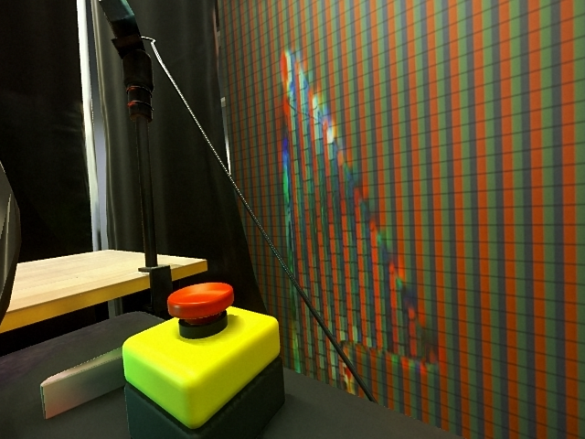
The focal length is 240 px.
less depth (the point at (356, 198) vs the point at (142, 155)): the point at (142, 155)
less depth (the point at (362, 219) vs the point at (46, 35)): the point at (362, 219)
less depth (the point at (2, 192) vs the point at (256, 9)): the point at (2, 192)
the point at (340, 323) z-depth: 28.0 inches
